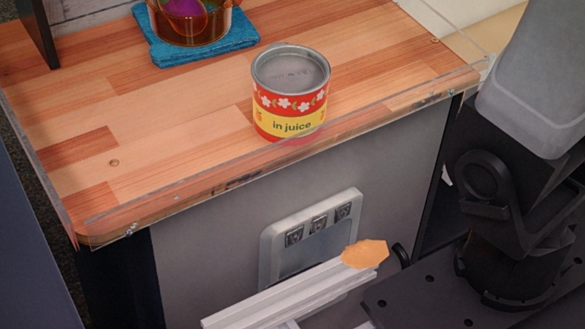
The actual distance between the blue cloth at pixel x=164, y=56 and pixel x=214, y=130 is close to 10.0 cm.
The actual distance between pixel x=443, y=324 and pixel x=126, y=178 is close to 27.0 cm.
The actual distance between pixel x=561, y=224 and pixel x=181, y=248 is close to 32.3 cm.
